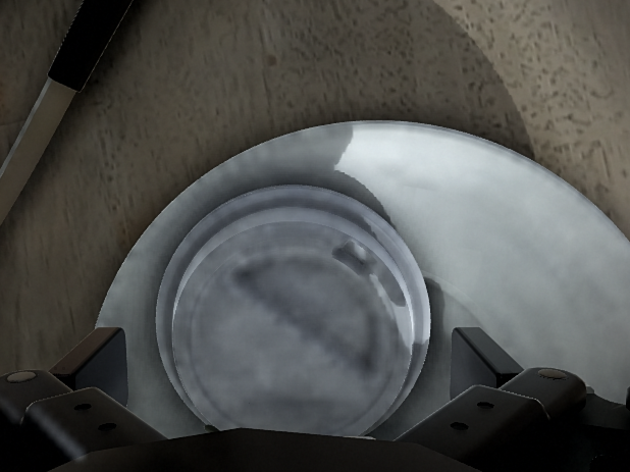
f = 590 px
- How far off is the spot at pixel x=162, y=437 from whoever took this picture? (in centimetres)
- 7.9 centimetres
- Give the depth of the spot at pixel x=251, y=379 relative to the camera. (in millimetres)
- 172 millimetres
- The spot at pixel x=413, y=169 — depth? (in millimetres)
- 183 millimetres
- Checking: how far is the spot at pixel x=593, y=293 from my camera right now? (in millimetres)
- 180 millimetres
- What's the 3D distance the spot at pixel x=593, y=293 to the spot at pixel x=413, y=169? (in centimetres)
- 6.4 centimetres
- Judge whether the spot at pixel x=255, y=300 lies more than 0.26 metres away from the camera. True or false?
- False
